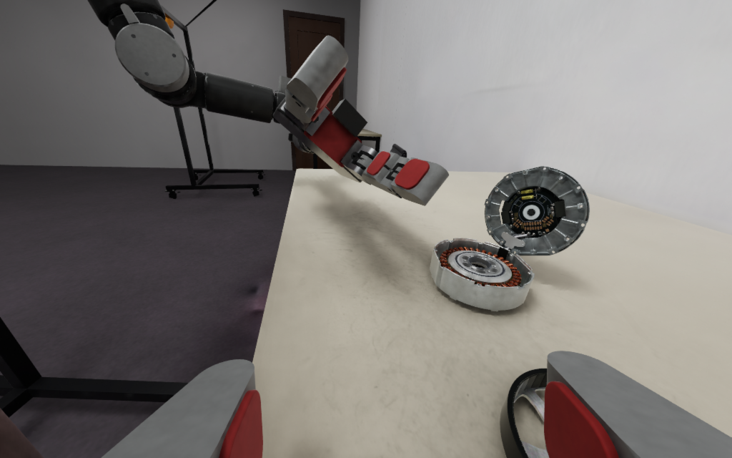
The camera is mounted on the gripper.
Q1. Depth-wise, which is further back, the spot at (700, 58) or the motor housing located at (509, 279)?
A1. the spot at (700, 58)

Q2. I want to know how far the spot at (185, 88) is from the camera. Use meters.
A2. 0.395 m

Q3. Q: distance between the spot at (104, 2) and the motor housing located at (509, 279)? Use meters.
A3. 0.592 m

Q4. Less than 0.98 m between the lens and the spot at (710, 236)? Return a boolean.
A4. true

